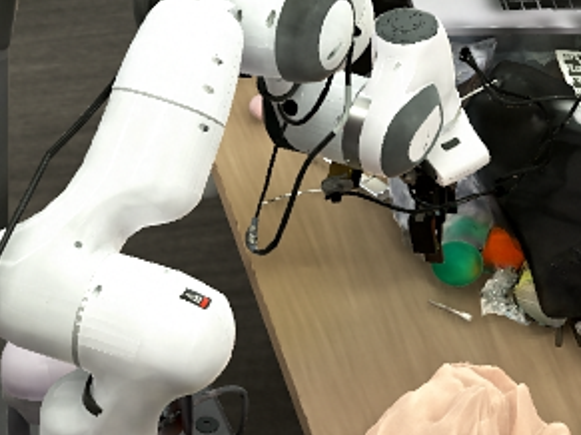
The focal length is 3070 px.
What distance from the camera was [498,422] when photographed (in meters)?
3.241

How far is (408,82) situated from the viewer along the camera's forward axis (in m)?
3.219

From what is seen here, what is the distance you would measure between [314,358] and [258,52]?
2.160ft

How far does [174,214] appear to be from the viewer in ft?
9.121

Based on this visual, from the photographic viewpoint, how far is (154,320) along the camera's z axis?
2.717 meters

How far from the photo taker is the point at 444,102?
3.293 m

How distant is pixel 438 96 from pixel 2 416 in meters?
0.569

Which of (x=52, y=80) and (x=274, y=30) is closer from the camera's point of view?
(x=274, y=30)

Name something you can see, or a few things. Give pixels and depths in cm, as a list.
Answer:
- green ball (462,264): 350.2 cm

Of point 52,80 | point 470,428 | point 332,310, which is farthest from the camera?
point 52,80

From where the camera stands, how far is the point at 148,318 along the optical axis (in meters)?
2.718

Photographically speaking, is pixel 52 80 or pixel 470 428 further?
pixel 52 80

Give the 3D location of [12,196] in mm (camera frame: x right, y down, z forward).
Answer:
(-430, -32, 4751)

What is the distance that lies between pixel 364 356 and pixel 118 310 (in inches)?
29.32

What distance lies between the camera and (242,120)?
148.53 inches

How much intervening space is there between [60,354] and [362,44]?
487 millimetres

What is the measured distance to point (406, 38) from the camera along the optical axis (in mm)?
3220

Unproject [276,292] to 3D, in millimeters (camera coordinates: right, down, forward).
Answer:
(-16, 86, 3512)
